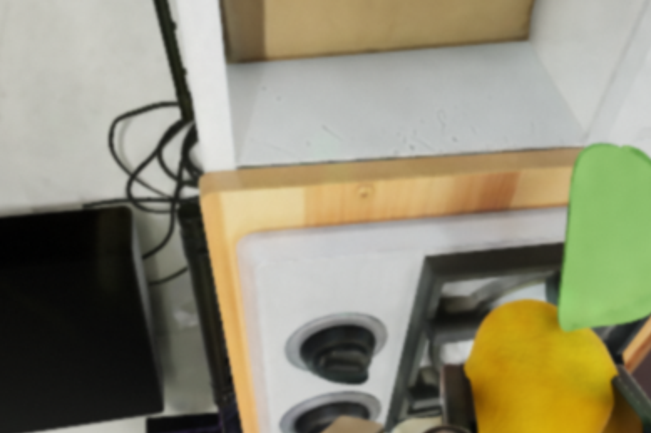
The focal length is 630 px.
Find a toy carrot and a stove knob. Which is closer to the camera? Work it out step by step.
Toy carrot: at (625, 261), depth ≈ 14.4 cm
Stove knob: at (343, 353), depth ≈ 28.9 cm
Compare the depths: 14.4 < 28.9
Closer: toy carrot
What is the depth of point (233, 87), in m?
0.262
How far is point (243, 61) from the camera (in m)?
0.272
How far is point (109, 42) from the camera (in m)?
0.740
